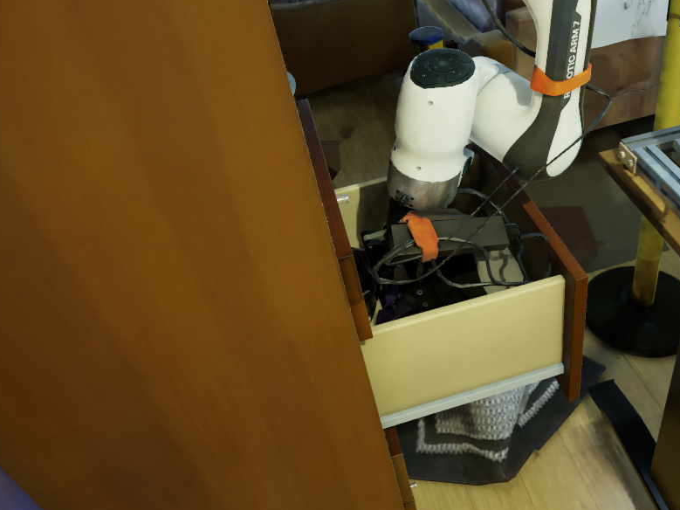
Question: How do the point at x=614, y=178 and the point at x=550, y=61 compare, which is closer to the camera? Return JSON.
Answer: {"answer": "point at x=550, y=61"}

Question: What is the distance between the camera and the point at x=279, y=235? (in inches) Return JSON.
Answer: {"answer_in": 22}

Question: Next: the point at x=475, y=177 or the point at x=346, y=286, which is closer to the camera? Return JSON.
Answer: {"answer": "point at x=346, y=286"}

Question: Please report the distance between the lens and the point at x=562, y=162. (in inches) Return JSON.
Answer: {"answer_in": 26}

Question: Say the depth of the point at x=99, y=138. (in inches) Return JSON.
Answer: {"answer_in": 18}

